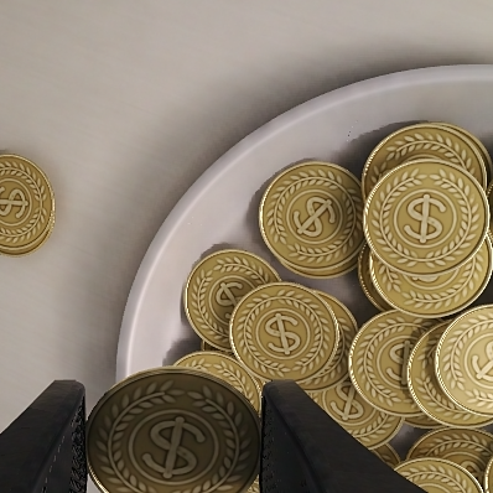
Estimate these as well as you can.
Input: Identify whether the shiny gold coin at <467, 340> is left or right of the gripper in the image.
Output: right
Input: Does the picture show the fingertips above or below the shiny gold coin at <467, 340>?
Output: below
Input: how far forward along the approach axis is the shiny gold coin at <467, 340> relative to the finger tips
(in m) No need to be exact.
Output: 0.07 metres
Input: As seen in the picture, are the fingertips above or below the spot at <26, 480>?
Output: above
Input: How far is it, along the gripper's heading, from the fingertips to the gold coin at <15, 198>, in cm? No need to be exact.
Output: 12 centimetres
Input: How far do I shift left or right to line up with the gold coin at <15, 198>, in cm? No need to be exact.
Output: left 6 centimetres
